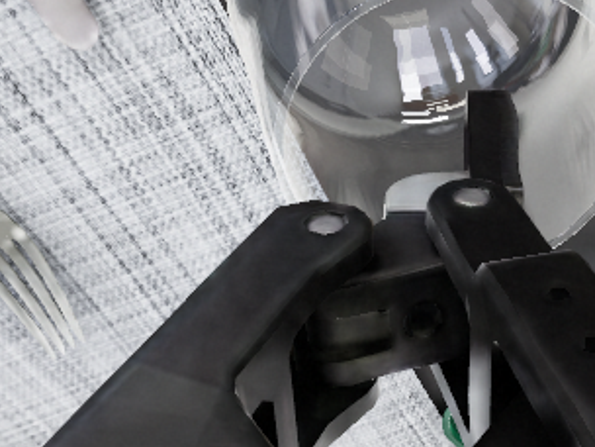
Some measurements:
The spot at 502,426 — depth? approx. 3.6 inches
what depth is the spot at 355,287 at approx. 4.7 inches
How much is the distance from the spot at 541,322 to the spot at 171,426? approx. 1.4 inches
